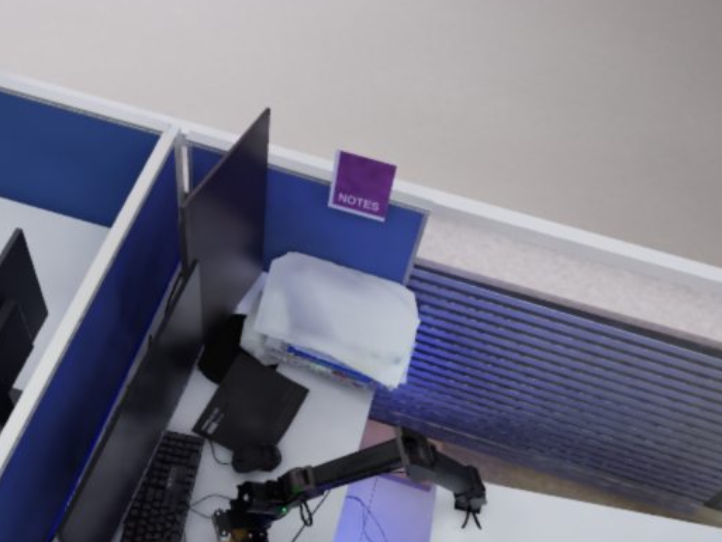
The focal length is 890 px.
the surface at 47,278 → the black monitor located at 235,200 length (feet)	2.2
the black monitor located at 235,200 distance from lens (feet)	6.5
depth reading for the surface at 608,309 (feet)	7.4
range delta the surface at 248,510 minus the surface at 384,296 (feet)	-1.6
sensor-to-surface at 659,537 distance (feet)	6.9
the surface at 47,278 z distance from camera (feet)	7.7
